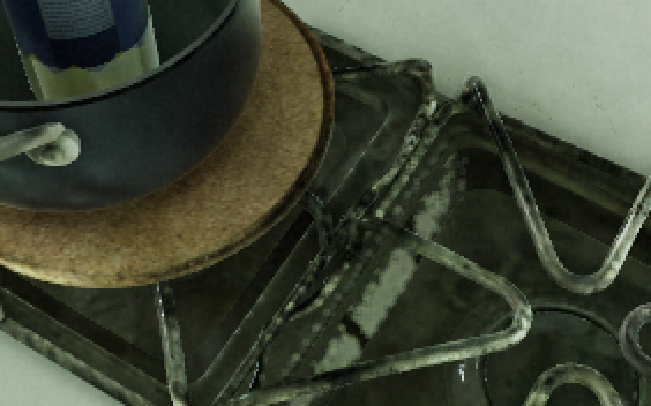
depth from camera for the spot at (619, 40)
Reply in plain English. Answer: Judging by eye, the spot at (619, 40) is 57.5 cm from the camera.
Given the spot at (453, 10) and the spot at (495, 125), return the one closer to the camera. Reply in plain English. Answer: Measured from the camera, the closer of the spot at (453, 10) and the spot at (495, 125) is the spot at (495, 125).
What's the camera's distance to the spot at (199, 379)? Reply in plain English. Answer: Looking through the camera, the spot at (199, 379) is about 47.3 cm away.
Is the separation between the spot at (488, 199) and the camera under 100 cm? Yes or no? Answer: Yes
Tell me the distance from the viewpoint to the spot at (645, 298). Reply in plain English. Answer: The spot at (645, 298) appears at a camera distance of 51.5 cm.
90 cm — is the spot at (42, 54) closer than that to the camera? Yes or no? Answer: Yes
